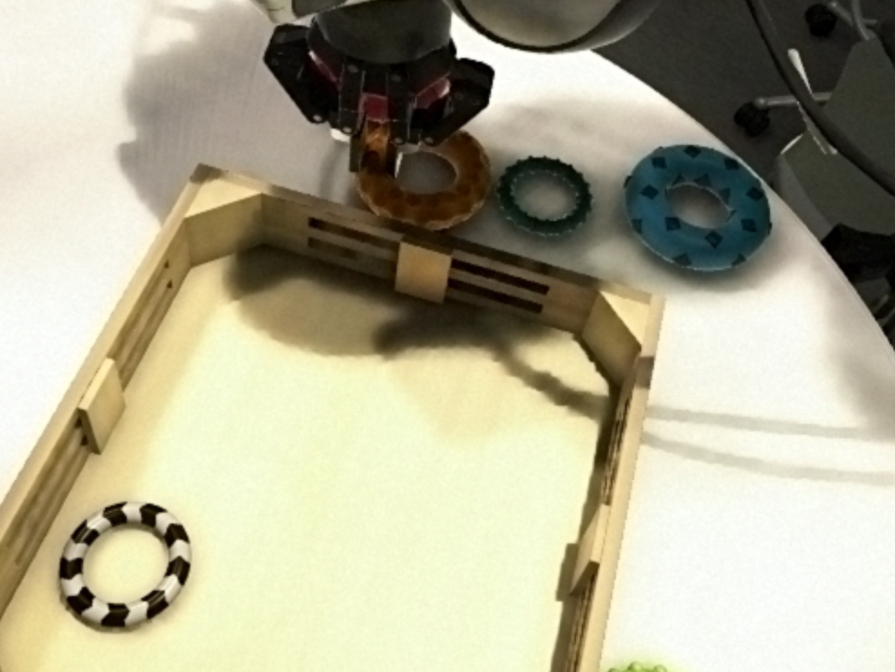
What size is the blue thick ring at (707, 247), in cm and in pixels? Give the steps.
Real span ≈ 9.5 cm
Endpoints: (646, 155), (749, 259)
Apparent span = √((749 - 646)² + (259 - 155)²) = 146 px
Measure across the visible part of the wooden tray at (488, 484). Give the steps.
Real span ≈ 28.0 cm
Endpoints: (41, 435), (610, 599)
Apparent span = √((610 - 41)² + (599 - 435)²) = 592 px
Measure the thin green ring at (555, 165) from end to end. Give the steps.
Real span ≈ 6.1 cm
Endpoints: (505, 173), (586, 219)
Apparent span = √((586 - 505)² + (219 - 173)²) = 93 px
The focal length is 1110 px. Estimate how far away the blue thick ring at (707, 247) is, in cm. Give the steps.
Depth = focal length × real span / apparent span = 1110 × 9.5 / 146 = 72.2 cm
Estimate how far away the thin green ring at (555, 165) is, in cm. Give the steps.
Depth = focal length × real span / apparent span = 1110 × 6.1 / 93 = 72.8 cm
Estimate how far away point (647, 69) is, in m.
2.349
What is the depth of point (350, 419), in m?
0.608
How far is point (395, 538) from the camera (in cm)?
57.0
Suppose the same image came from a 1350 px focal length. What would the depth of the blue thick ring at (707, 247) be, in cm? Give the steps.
Depth = focal length × real span / apparent span = 1350 × 9.5 / 146 = 87.8 cm
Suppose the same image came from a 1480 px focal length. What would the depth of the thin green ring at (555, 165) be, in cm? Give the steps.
Depth = focal length × real span / apparent span = 1480 × 6.1 / 93 = 97.1 cm
